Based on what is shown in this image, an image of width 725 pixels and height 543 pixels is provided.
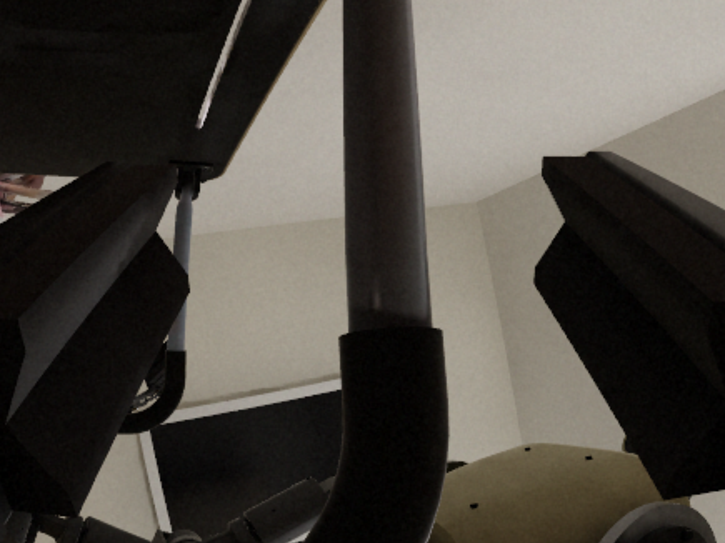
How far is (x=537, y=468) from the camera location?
63.3 centimetres

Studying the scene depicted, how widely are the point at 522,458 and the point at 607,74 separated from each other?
0.983 metres

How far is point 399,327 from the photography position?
0.383 ft

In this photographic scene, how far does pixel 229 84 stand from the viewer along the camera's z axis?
43.4 cm

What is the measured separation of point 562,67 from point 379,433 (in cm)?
129.1

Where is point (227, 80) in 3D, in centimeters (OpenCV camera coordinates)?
(-9.3, -13.0, 42.9)

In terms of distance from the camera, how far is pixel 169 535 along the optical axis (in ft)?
3.039

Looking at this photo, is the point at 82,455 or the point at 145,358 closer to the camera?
the point at 82,455

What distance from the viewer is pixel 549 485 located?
0.575 m

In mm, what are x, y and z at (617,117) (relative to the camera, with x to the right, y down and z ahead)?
(728, -437, 1742)

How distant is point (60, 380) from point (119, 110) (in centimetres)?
45.3

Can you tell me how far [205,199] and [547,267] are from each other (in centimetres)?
184.8

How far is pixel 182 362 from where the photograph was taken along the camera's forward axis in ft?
1.961

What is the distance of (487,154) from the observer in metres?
1.953

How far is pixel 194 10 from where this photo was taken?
33.6 centimetres

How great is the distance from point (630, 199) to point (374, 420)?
0.060 m

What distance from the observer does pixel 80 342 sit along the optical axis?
0.228 feet

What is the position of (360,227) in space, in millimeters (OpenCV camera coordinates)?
(0, -8, 125)

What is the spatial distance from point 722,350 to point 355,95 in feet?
0.322
